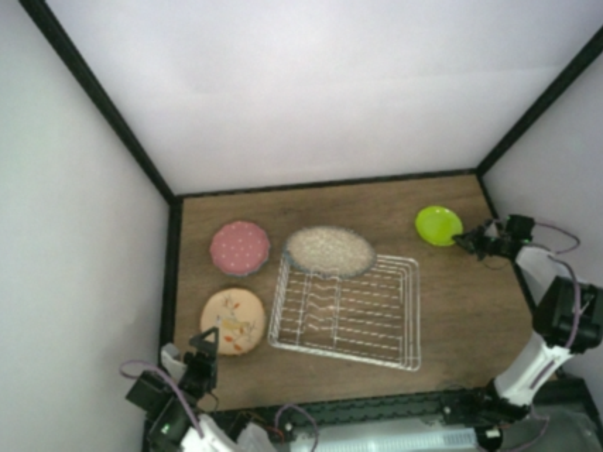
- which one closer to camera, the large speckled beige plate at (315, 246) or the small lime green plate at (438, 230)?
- The large speckled beige plate.
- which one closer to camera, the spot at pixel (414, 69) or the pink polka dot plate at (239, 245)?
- The spot at pixel (414, 69).
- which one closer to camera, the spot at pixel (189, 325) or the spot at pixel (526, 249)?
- The spot at pixel (526, 249).
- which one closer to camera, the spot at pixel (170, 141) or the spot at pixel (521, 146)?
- The spot at pixel (170, 141).
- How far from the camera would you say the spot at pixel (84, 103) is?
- About 705 millimetres.
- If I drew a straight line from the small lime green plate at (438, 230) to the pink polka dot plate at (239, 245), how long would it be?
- About 687 millimetres.
